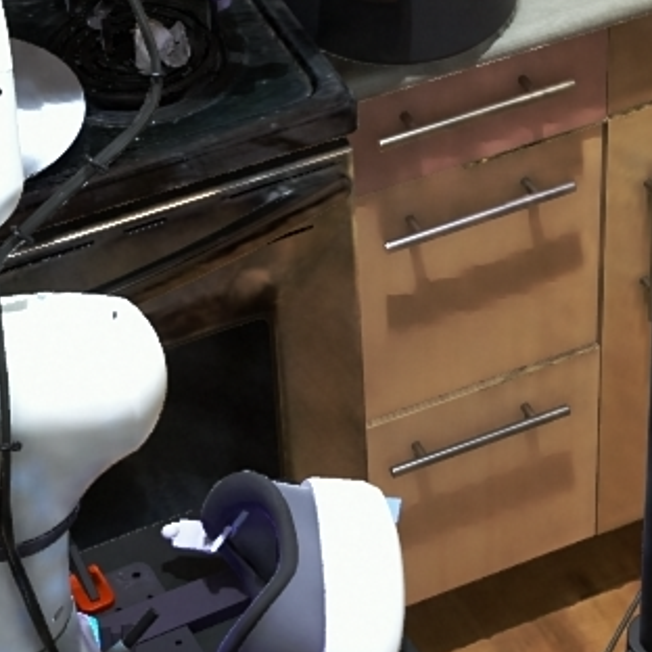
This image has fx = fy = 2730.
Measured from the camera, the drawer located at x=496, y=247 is 2.66 m away.
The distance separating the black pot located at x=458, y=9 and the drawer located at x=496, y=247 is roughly 0.35 m.
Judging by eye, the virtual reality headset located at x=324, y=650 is 1.93 m from the camera.
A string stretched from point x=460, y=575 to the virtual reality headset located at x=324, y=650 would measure 1.02 m.
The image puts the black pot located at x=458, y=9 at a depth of 2.38 m.
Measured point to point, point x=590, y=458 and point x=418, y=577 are 0.22 m apart.
